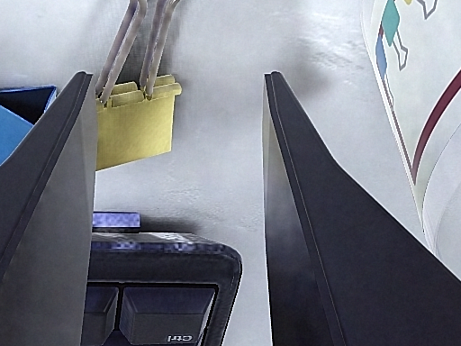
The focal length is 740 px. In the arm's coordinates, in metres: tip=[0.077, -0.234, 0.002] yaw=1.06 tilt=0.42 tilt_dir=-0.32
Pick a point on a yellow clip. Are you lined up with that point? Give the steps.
Yellow clip: pixel (136, 126)
Going straight down, the gripper lands at: (172, 9)
Gap right in the picture ≈ -0.008 m
Gap up in the picture ≈ -0.020 m
Picture right, in the arm's axes = (cos(yaw), sin(yaw)) = (cos(1.06), sin(1.06)) = (0.489, 0.872)
Picture up, in the arm's axes = (-sin(yaw), cos(yaw)) = (-0.872, 0.489)
Move = gap right * picture right + gap up * picture up = -0.008 * (0.489, 0.872) + (-0.020) * (-0.872, 0.489) = (0.014, -0.017) m
Target = tip + move = (0.077, -0.234) + (0.014, -0.017) = (0.091, -0.251) m
Length of the move = sqrt(0.014^2 + (-0.017)^2) = 0.022 m
Lined up (within 0.02 m)? 0.022 >= 0.02, so no
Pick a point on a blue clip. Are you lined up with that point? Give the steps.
Blue clip: pixel (4, 112)
Going straight down, the gripper lands at: (172, 9)
Gap right in the picture ≈ -0.034 m
Gap up in the picture ≈ -0.018 m
Picture right, in the arm's axes = (cos(yaw), sin(yaw)) = (cos(1.06), sin(1.06)) = (0.489, 0.872)
Picture up, in the arm's axes = (-sin(yaw), cos(yaw)) = (-0.872, 0.489)
Move = gap right * picture right + gap up * picture up = -0.034 * (0.489, 0.872) + (-0.018) * (-0.872, 0.489) = (-0.001, -0.038) m
Target = tip + move = (0.077, -0.234) + (-0.001, -0.038) = (0.076, -0.272) m
Length of the move = sqrt((-0.001)^2 + (-0.038)^2) = 0.038 m
Lined up (within 0.02 m)? 0.038 >= 0.02, so no
